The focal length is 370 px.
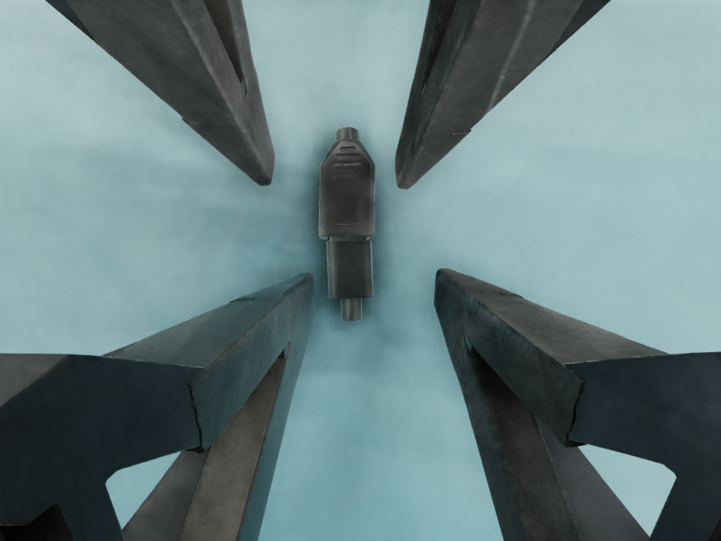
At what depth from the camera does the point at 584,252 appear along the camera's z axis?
0.126 metres

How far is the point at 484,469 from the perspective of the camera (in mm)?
75

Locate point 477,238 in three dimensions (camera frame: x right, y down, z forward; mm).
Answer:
(40, -11, 126)

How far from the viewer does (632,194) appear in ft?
0.419

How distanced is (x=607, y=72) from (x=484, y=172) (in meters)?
0.057

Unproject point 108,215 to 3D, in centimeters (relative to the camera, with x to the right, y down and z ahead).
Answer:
(-8.4, -1.8, 12.4)

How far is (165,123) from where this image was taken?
0.126 meters

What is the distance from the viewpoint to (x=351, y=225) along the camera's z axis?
0.115 meters

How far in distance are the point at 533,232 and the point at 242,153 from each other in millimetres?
96

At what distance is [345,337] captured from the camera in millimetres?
123

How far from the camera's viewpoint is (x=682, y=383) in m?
0.033

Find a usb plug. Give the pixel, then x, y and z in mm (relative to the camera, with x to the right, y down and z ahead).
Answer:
[349, 256], at (-3, -5, 117)

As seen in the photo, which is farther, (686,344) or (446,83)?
(686,344)

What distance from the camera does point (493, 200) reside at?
127 mm

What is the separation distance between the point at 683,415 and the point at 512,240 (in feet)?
0.324

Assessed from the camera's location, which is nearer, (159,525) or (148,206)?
(159,525)

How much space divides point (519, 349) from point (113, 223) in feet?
0.421

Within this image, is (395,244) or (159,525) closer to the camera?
(159,525)
